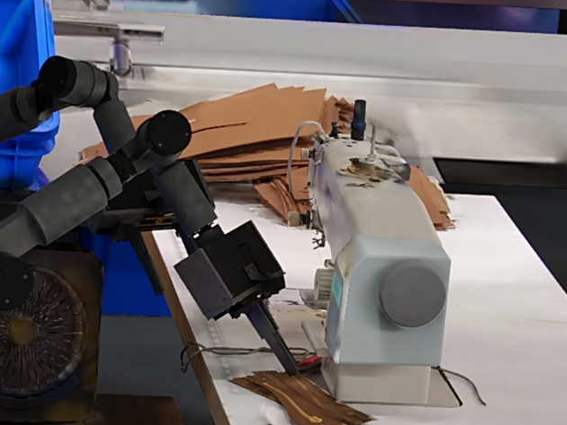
Which has the larger distance to the camera, the surface at <168, 49> or the brown zipper near <353, 416>? -> the surface at <168, 49>
Between the surface at <178, 125> and the surface at <131, 77>, how much farther out is the latter? No need to be exact. -> 1.3 m
I want to know how far the surface at <165, 82> is from the camera. No need to be exact. -> 5.6 m
Depth to the surface at <40, 358>, please. No need to be exact. -> 5.5 m
Could you estimate how far the surface at <145, 147> is from the camera? No need to be exact. -> 4.3 m
Checking: how far is the brown zipper near <353, 416> from the surface at <178, 125>? No need to be exact. -> 0.4 m
If I drew a straight line from the surface at <145, 147> to the surface at <40, 358>, how long would it be? No need to be exact. -> 1.3 m
